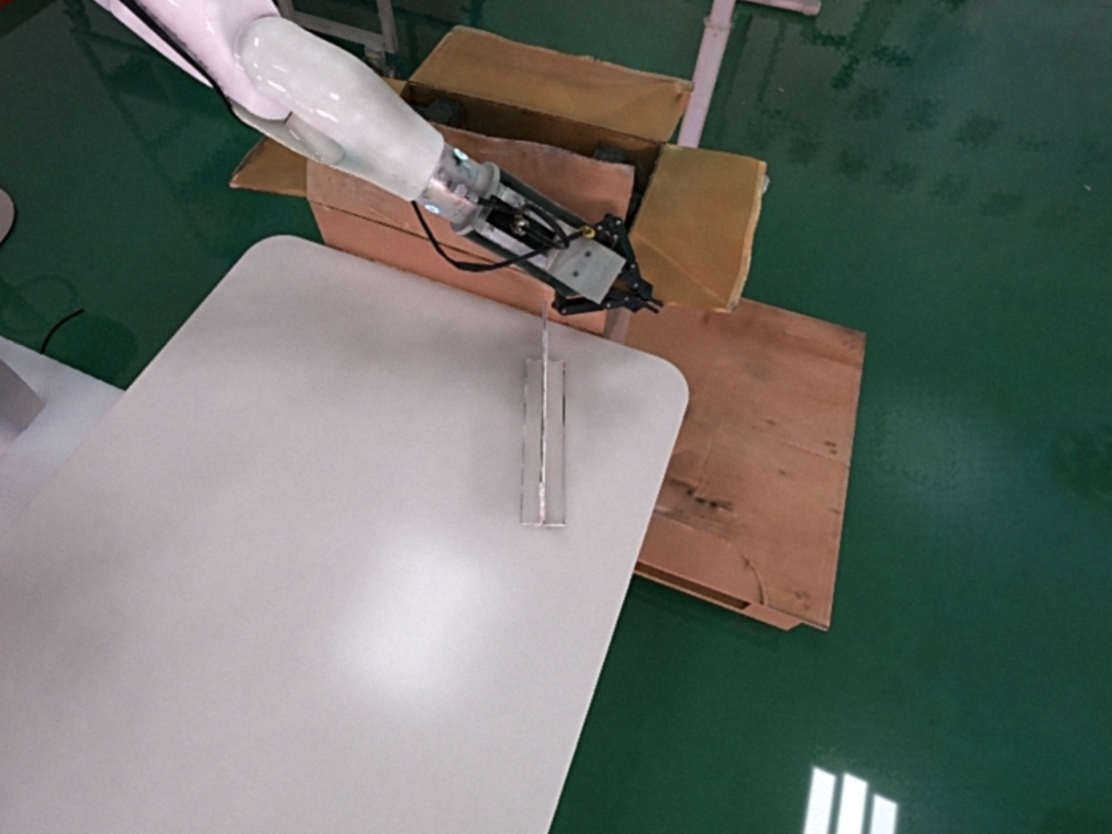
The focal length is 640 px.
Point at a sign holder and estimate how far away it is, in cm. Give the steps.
Location: (548, 429)
Endpoints: (542, 329), (542, 524)
Apparent size = 524 - 329 = 195 px
True size ≈ 19.3 cm
Distance = focal length * true size / apparent size = 640 * 19.3 / 195 = 63.3 cm
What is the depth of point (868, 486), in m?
1.347
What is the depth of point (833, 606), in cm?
121.9
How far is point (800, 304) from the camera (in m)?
1.600
